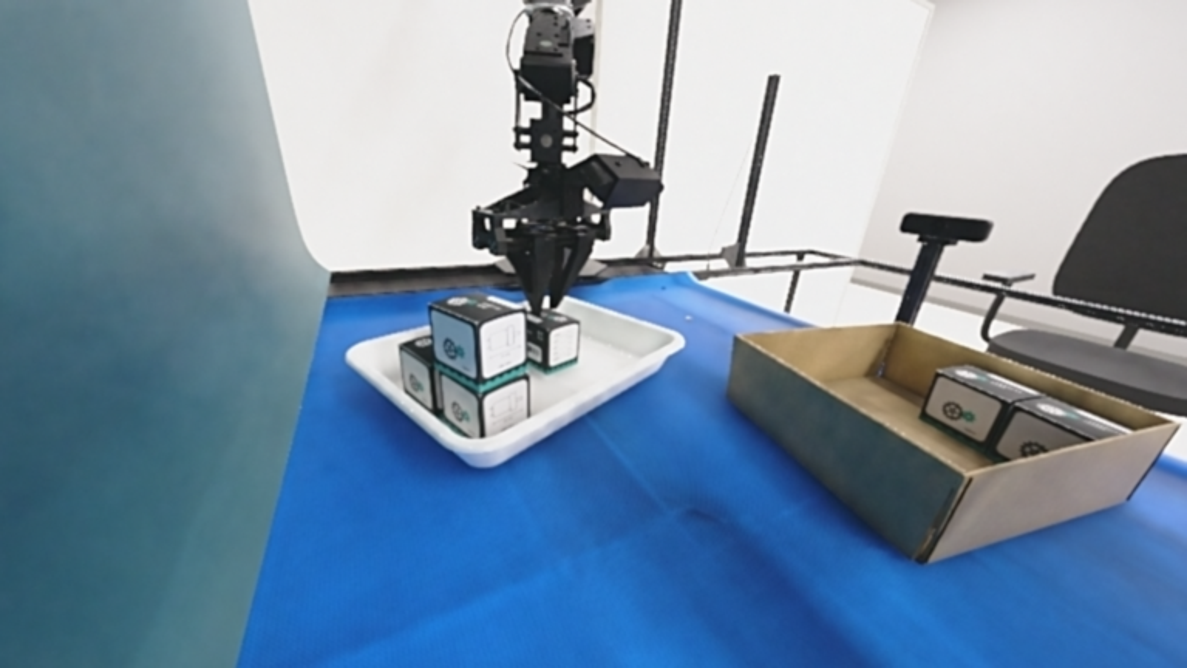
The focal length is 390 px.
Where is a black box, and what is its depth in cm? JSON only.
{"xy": [495, 354], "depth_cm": 28.4}
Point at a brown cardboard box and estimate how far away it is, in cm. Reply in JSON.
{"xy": [824, 371], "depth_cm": 44.8}
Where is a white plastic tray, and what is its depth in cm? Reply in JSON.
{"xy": [606, 348], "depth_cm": 50.4}
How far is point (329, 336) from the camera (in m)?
0.499
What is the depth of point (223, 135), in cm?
36.7
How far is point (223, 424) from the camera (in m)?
0.251
